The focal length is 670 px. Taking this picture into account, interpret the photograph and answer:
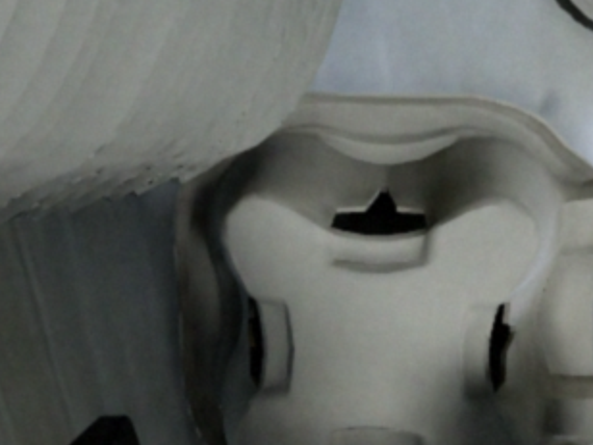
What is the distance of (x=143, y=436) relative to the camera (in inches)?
7.65

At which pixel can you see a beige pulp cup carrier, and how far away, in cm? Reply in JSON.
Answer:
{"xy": [416, 403], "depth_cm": 12.7}

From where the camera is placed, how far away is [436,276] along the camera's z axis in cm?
12.5

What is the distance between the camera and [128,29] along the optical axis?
6.8cm

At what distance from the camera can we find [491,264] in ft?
0.404

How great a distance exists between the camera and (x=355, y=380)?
0.129m

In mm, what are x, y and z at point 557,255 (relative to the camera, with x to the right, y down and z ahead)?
(64, 8, 158)

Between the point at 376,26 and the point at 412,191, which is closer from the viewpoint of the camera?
the point at 412,191

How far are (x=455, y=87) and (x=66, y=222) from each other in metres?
0.109

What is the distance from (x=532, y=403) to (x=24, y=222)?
14.1 cm

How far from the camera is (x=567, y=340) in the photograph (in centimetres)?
16.3

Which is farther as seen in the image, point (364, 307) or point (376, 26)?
point (376, 26)

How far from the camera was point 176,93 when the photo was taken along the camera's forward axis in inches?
3.30

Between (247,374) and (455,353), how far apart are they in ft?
0.157

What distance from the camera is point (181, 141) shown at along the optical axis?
3.91 inches

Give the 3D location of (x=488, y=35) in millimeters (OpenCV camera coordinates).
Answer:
(47, -45, 165)

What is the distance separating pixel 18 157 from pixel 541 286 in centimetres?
12.9
